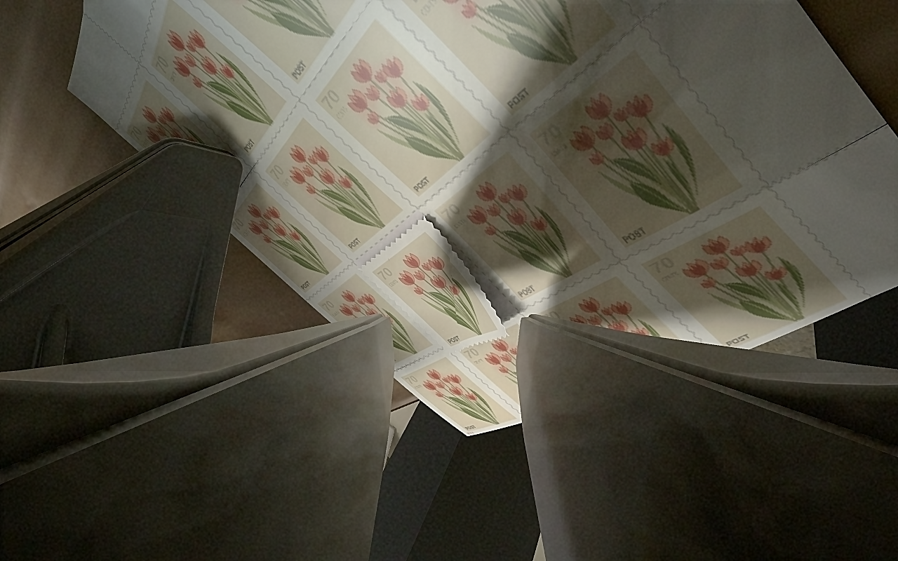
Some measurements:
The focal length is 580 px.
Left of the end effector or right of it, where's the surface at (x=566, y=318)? Looks like right.
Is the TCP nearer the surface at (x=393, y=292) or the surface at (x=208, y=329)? The closer one is the surface at (x=393, y=292).
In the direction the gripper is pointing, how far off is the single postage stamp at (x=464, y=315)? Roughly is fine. The single postage stamp at (x=464, y=315): 1 centimeter.
